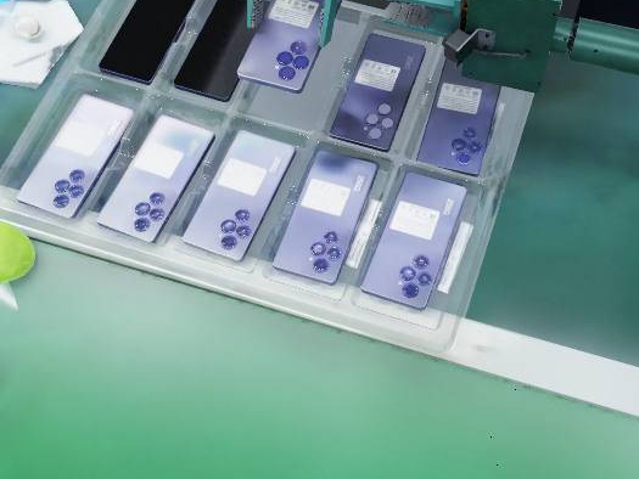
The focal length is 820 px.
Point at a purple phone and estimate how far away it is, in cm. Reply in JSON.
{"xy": [377, 69], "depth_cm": 105.6}
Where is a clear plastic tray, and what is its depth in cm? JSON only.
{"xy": [253, 103], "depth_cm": 105.2}
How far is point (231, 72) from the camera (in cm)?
106.2
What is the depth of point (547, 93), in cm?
104.9
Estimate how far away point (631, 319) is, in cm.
92.2
